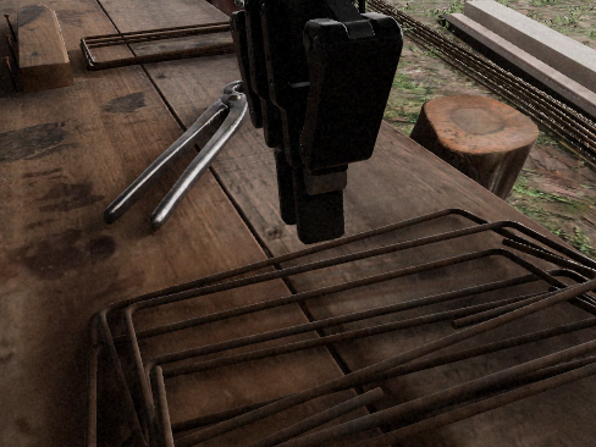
Between the wooden block at [36, 38] and the point at [352, 66], which is nearer the lens?
A. the wooden block at [36, 38]
B. the point at [352, 66]
B.
Note to self: check how much farther the point at [242, 353] is from the camera than the point at [594, 443].
A. 5 cm
B. 4 cm
B.
If you stretched a string from the wooden block at [36, 38] straight to the point at [352, 66], how long would it be?
A. 84 cm
B. 129 cm
C. 55 cm
D. 198 cm
C.
what is distance of the point at [303, 12] to the camera
A. 10 cm
B. 20 cm
B.
Tell me the distance from the viewpoint to the point at [434, 227].
A. 34 cm
B. 22 cm
A.
